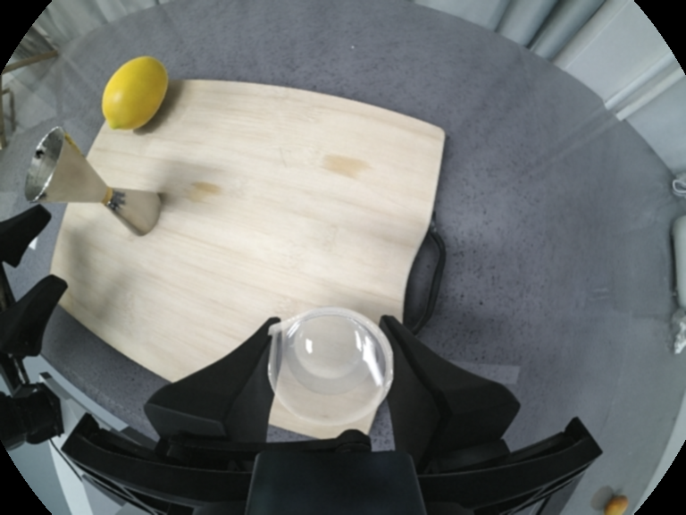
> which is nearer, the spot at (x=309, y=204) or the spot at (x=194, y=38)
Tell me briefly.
Going with the spot at (x=309, y=204).
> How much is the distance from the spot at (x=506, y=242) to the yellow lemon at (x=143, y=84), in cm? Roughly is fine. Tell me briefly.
~36 centimeters
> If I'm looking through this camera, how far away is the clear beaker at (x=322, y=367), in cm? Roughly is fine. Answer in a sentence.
Its depth is about 12 centimeters.
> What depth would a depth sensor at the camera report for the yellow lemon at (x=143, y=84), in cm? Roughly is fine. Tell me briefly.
Roughly 15 centimeters from the viewpoint.
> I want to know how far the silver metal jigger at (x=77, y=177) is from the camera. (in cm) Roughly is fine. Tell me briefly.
Around 9 centimeters.
